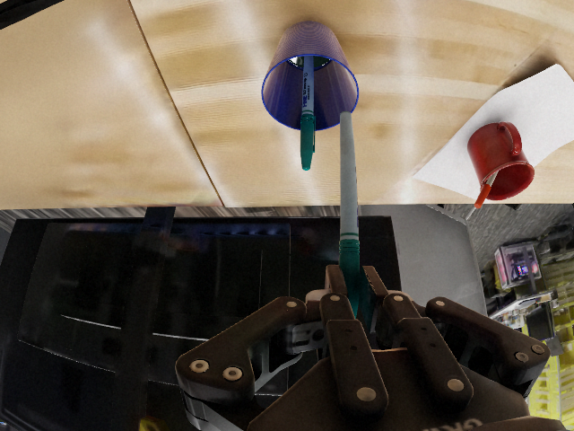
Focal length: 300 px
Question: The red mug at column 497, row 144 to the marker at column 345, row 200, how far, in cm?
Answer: Somewhere around 29.7 cm.

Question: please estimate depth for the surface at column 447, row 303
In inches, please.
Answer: Somewhere near 4.4 in.

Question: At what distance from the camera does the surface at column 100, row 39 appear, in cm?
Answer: Maybe 25.6 cm.

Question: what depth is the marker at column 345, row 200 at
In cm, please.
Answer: I'd estimate 17.1 cm.

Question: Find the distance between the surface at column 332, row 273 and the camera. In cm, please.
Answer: The surface at column 332, row 273 sits about 14.8 cm away.

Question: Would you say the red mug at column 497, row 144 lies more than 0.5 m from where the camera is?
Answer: Nope.

